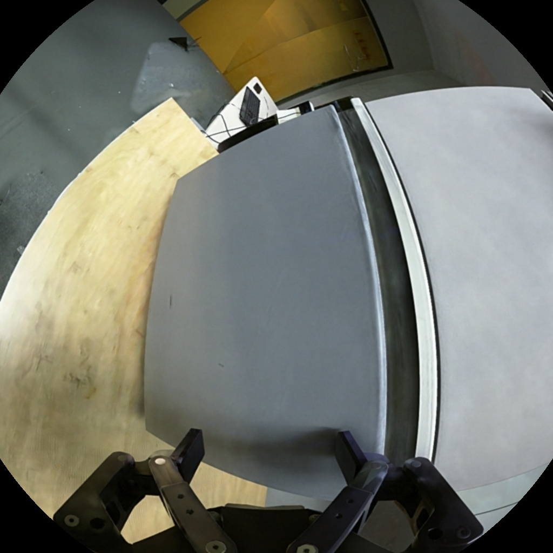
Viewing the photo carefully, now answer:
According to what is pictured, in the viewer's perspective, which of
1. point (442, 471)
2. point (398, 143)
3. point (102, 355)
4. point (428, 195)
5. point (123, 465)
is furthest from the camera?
point (102, 355)

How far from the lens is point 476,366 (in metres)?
0.10

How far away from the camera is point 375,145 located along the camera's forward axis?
0.17 m

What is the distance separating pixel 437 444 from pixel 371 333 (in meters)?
0.09

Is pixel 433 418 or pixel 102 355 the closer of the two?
pixel 433 418

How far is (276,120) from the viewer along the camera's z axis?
64.8cm

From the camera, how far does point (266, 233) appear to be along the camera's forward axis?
197 mm

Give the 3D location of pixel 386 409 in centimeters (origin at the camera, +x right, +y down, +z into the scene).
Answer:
(7.4, 8.9, 12.2)

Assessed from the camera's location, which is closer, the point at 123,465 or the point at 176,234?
the point at 123,465

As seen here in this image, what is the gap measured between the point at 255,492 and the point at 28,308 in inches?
24.29

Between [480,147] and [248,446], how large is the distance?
32.7 centimetres

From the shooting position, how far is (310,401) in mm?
136

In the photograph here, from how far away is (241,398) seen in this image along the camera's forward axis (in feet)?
0.53

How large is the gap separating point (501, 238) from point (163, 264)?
0.35m

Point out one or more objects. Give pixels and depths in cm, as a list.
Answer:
- keyboard [250,103]: 111.1 cm

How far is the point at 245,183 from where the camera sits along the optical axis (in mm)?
233

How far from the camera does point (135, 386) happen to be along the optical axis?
25.5 cm

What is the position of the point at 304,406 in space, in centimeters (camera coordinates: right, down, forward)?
(1.9, 8.8, 13.7)
